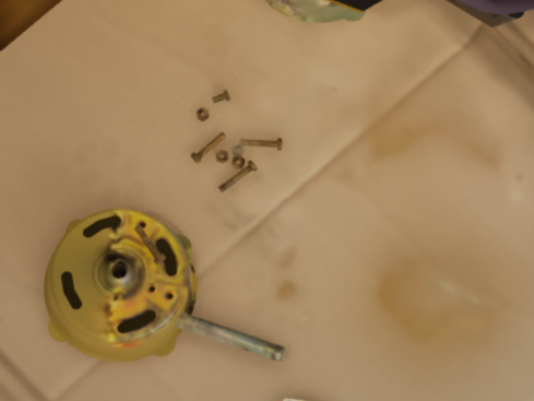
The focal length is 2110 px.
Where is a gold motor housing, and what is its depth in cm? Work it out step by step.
Pixel: (154, 305)
Edge pixels: (164, 224), (164, 355)
Size in pixels = 355 - 224 = 131 px
Actual size: about 7.4 cm
Depth = focal length * actual size / size in pixels = 2110 * 7.4 / 131 = 119.2 cm
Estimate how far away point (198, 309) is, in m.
1.168
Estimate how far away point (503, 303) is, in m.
1.183
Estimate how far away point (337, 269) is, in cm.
118.0
